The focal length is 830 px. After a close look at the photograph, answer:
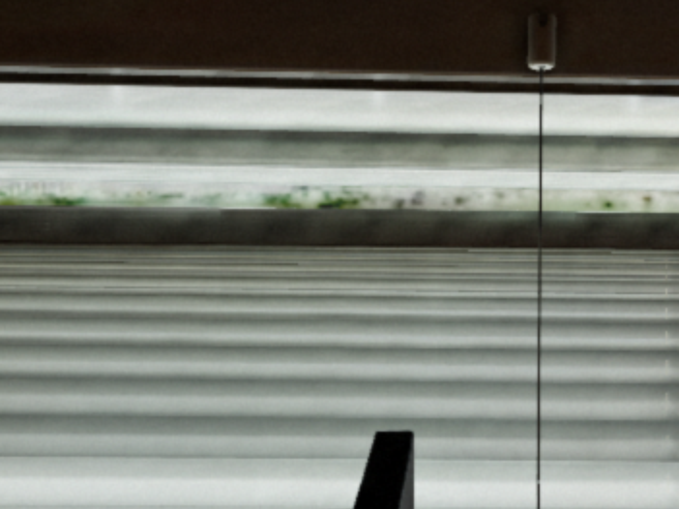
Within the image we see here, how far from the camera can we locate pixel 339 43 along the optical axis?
1.281ft

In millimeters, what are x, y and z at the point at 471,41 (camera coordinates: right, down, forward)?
(61, -97, 382)

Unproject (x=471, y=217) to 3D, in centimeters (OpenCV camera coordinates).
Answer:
(6.8, -1.9, 42.5)

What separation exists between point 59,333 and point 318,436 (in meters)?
0.147

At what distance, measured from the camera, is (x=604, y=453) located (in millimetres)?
408

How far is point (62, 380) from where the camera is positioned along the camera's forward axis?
451mm

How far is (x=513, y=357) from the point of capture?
1.389ft

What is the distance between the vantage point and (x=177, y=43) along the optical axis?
40.1 cm

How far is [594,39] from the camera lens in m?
0.373

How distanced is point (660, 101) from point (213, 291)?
0.816 ft

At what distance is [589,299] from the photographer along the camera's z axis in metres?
0.415

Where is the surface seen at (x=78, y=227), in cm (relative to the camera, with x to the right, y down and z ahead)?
(-13.0, -1.2, 45.5)

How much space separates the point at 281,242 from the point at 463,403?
126 millimetres

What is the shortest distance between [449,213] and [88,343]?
197 millimetres

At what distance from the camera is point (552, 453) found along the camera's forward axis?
41.2cm

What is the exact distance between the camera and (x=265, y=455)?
43.1 centimetres

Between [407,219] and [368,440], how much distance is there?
0.386 feet
